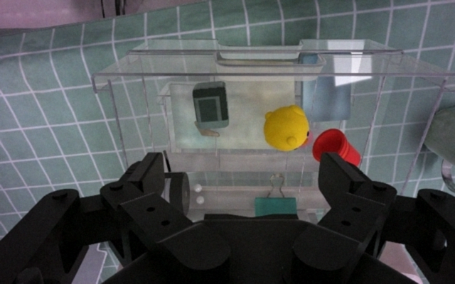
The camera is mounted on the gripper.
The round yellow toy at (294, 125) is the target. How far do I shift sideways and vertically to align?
4.0 centimetres to the right, then 1.1 centimetres up
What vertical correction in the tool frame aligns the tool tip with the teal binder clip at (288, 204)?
7.4 centimetres down
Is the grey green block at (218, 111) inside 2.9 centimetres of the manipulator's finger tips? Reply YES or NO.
NO
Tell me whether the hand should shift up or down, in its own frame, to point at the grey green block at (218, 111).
up
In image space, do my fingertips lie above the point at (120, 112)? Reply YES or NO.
NO
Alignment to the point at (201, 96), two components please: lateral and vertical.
2.6 centimetres to the left, then 3.0 centimetres up
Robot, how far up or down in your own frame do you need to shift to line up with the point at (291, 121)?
1.3 centimetres up
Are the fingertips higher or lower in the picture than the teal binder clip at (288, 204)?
higher
